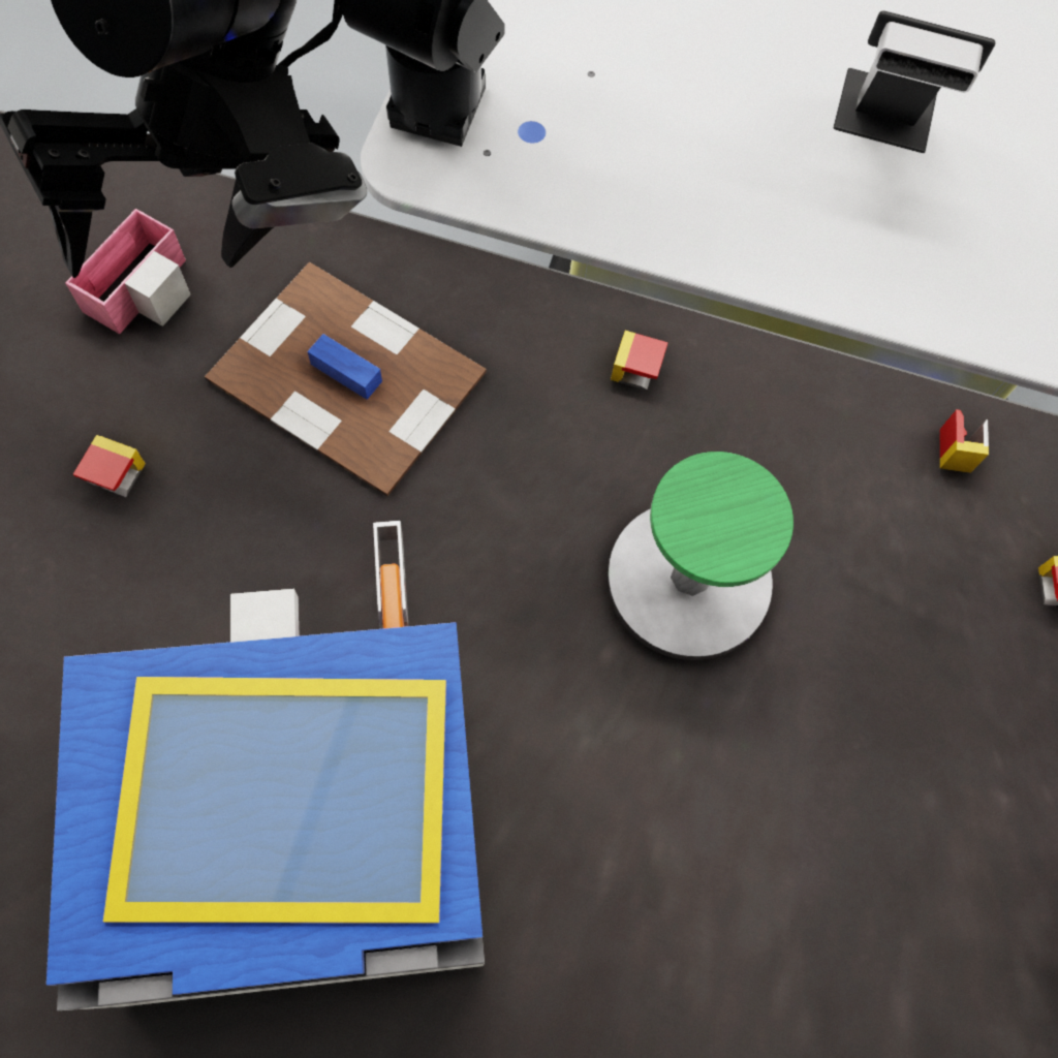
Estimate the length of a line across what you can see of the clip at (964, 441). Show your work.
Actual size ~ 3.1 cm
Edge pixels: (940, 441), (988, 441)
Apparent size = 988 - 940 = 48 px
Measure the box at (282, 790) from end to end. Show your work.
Actual size ~ 18.0 cm
Edge pixels: (55, 810), (468, 775)
Apparent size = sqrt((468 - 55)**2 + (810 - 775)**2) = 414 px
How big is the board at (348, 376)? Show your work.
Actual size ~ 14.0 cm
Edge pixels: (258, 318), (438, 433)
Apparent size = sqrt((438 - 258)**2 + (433 - 318)**2) = 214 px
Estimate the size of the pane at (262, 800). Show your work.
Actual size ~ 14.0 cm
Edge pixels: (120, 799), (442, 802)
Apparent size = sqrt((442 - 120)**2 + (802 - 799)**2) = 322 px
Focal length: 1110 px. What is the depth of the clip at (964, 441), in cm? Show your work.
Depth = focal length * actual size / apparent size = 1110 * 3.1 / 48 = 71.7 cm
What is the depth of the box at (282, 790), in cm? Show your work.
Depth = focal length * actual size / apparent size = 1110 * 18.0 / 414 = 48.3 cm
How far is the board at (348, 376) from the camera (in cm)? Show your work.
Depth = focal length * actual size / apparent size = 1110 * 14.0 / 214 = 72.6 cm
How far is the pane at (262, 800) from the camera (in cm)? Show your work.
Depth = focal length * actual size / apparent size = 1110 * 14.0 / 322 = 48.3 cm
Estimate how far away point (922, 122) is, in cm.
77.7
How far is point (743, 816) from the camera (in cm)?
60.1
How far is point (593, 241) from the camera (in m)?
0.726
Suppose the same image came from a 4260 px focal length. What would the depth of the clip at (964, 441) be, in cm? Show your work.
Depth = focal length * actual size / apparent size = 4260 * 3.1 / 48 = 275.1 cm
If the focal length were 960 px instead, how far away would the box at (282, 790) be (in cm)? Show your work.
Depth = focal length * actual size / apparent size = 960 * 18.0 / 414 = 41.7 cm
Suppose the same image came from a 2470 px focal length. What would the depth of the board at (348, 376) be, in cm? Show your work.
Depth = focal length * actual size / apparent size = 2470 * 14.0 / 214 = 161.6 cm
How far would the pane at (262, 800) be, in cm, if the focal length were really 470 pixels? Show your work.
Depth = focal length * actual size / apparent size = 470 * 14.0 / 322 = 20.4 cm
